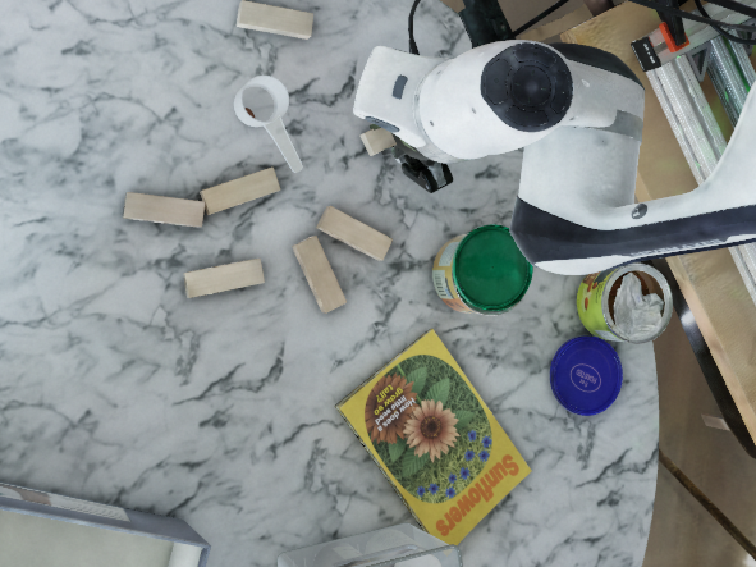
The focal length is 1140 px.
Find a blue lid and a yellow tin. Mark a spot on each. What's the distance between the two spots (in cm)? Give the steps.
Blue lid: at (585, 364), depth ≈ 124.2 cm
Yellow tin: at (653, 316), depth ≈ 122.2 cm
Difference across the image ≈ 8.9 cm
Depth difference = 124.2 − 122.2 = 2.0 cm
Straight-line distance = √(difference across the image² + depth difference²) = √(8.9² + 2.0²) = 9.1 cm
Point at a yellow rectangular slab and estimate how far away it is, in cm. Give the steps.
Position in the image: (430, 424)
Edge pixels: (382, 366), (487, 513)
Size in the image = √((487 − 382)² + (513 − 366)²) = 181 px
Actual size ≈ 18.9 cm
Distance = focal length × actual size ÷ size in the image = 1140 × 18.9 ÷ 181 = 119.0 cm
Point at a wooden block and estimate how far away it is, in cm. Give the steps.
Position in the image: (188, 211)
Edge pixels: (124, 204), (203, 214)
Size in the image = √((203 − 124)² + (214 − 204)²) = 80 px
Actual size ≈ 7.5 cm
Distance = focal length × actual size ÷ size in the image = 1140 × 7.5 ÷ 80 = 106.9 cm
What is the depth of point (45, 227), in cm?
107.2
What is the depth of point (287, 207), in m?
1.153
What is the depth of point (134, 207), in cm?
108.6
